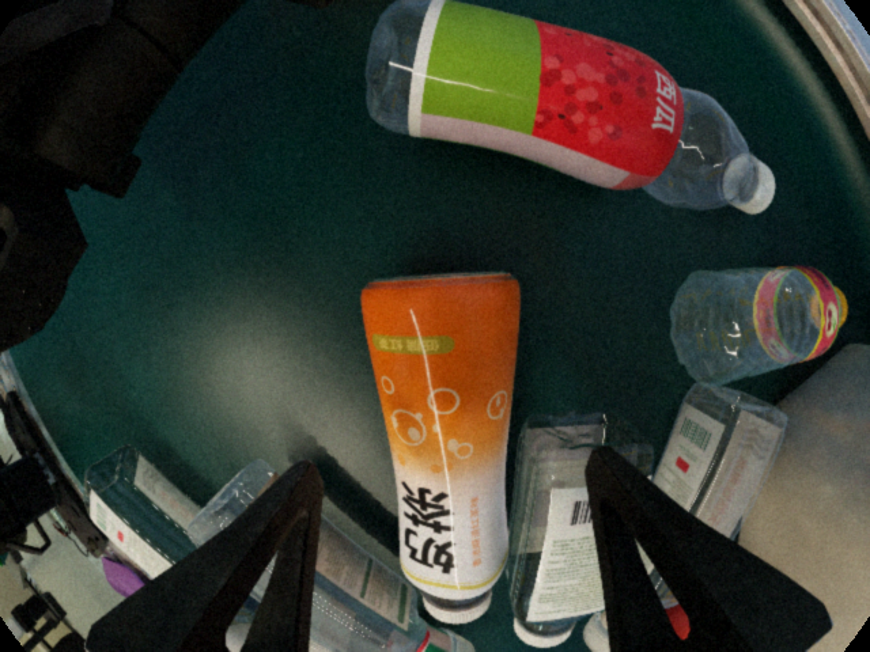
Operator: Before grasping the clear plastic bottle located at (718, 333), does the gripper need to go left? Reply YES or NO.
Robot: NO
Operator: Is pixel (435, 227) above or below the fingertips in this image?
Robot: Pixel (435, 227) appears above the fingertips in the image.
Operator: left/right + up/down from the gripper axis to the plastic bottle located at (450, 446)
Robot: To center the plastic bottle located at (450, 446) on the tool axis, the gripper moves 1 millimeter to the left and 15 millimeters down.
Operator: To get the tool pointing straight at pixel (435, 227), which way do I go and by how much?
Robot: In the plane at right angles to the fingers, the tool must move to align with pixel (435, 227) by 7 millimeters to the left and 39 millimeters up.
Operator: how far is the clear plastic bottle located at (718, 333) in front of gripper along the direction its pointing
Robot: The remaining forward travel before the fingers are even with the clear plastic bottle located at (718, 333) is 45 millimeters.
